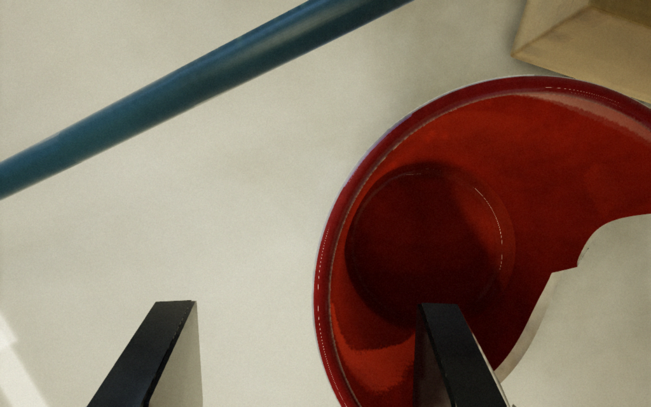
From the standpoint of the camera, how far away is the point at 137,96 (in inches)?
4.58

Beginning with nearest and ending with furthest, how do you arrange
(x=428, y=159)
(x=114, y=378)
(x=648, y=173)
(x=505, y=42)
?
(x=114, y=378) → (x=648, y=173) → (x=428, y=159) → (x=505, y=42)

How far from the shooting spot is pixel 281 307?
22.0 cm

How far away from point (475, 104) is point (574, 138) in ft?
0.113

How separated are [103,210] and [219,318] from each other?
0.199ft

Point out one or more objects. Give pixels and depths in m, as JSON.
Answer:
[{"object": "blue cord", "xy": [285, 32], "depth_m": 0.103}]

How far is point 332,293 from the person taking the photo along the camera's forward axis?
11.5cm

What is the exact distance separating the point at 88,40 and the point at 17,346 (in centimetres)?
12.0

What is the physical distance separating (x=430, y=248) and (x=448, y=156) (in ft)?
0.133

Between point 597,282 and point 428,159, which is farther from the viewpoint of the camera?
point 597,282

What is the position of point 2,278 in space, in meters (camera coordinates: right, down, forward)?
(-0.122, 0.028, 0.216)

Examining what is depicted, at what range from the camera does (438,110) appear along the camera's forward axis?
11.1 cm

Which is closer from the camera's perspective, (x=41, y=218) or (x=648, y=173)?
(x=648, y=173)

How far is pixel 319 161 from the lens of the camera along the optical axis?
22.0 cm

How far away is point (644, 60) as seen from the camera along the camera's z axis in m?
0.184

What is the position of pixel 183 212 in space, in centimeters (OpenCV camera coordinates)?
(-5.4, 0.4, 21.8)

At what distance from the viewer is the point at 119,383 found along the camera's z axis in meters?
0.072

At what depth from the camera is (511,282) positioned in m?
0.208
